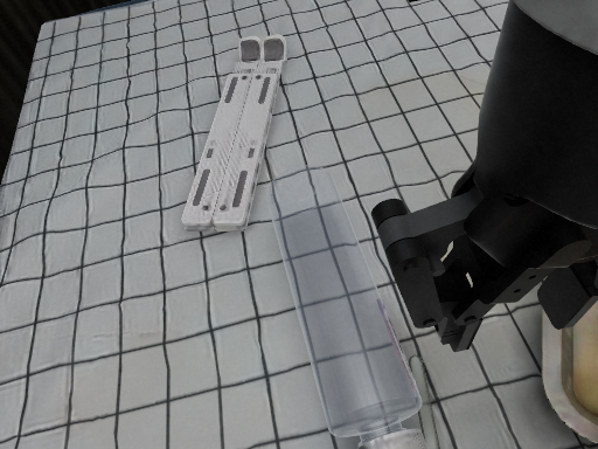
**need distance the point at (30, 353) to the white folding stand at (243, 157)**
Approximately 10.1 inches.

**What's the z-distance of the clear plastic water bottle at (325, 282) from the camera?**
Approximately 12.5 inches.

**Quick check: how far is the point at (492, 101) from the clear plastic water bottle at (325, 282)?**
Approximately 8.3 inches.

**In this picture, how far from the camera is the white folding stand at (243, 157)?**
Approximately 18.3 inches.

**Say which is more distant from the camera: the point at (143, 38) or the point at (532, 319).**
The point at (143, 38).

